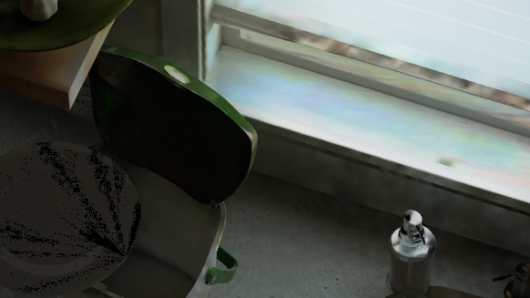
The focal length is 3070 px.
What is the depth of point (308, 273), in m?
4.505
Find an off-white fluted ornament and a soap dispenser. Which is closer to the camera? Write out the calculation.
Off-white fluted ornament: at (39, 1), depth ≈ 391.0 cm
Soap dispenser: at (408, 266), depth ≈ 440.0 cm
Depths: 391.0 < 440.0
Answer: off-white fluted ornament
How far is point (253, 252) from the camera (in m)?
4.520
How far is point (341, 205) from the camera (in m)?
4.576
